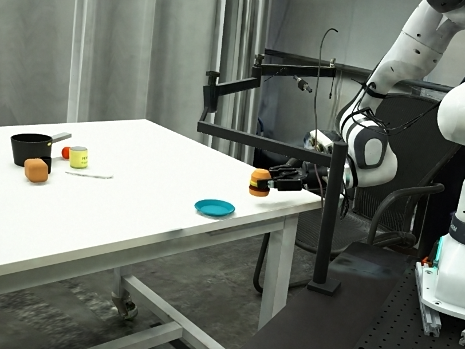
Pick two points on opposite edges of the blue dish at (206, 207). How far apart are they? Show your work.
True size ≈ 9.5 cm
Edges: (195, 207), (235, 207)
Apparent size = 235 - 195 = 40 px
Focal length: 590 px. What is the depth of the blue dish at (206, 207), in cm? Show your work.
Depth = focal length × true size / apparent size = 590 × 9.5 / 40 = 140.1 cm
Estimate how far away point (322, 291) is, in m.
1.183
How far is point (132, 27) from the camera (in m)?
2.794
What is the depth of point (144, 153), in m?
1.784
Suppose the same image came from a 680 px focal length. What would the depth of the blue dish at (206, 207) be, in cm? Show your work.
Depth = focal length × true size / apparent size = 680 × 9.5 / 40 = 161.5 cm
